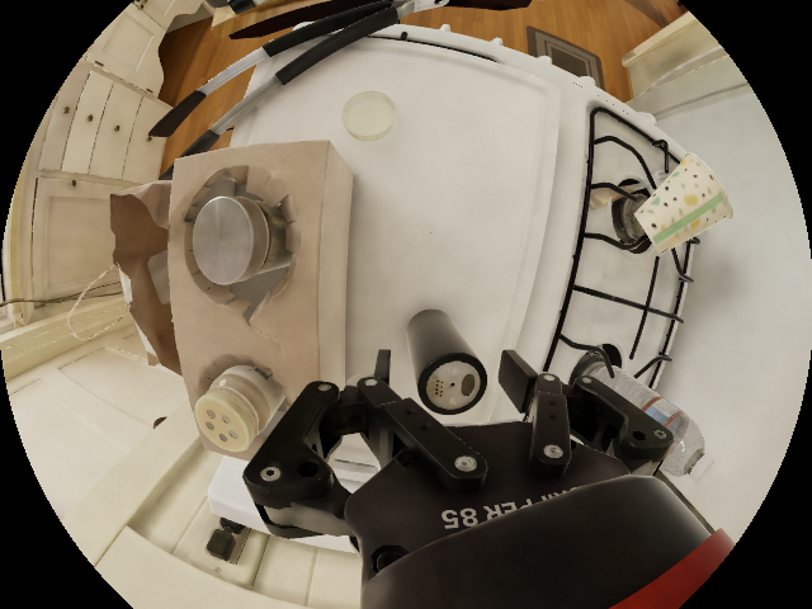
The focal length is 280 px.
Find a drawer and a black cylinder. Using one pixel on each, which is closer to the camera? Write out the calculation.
Drawer: at (118, 168), depth ≈ 69.2 cm
Black cylinder: at (466, 378), depth ≈ 14.1 cm
Comparison: 14.1 < 69.2
Answer: black cylinder
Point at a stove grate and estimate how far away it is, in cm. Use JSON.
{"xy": [582, 226], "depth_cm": 25.2}
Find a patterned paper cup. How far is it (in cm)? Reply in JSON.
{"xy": [699, 197], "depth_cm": 15.6}
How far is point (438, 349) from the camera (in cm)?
14.5
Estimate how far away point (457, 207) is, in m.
0.21
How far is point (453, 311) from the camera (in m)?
0.23
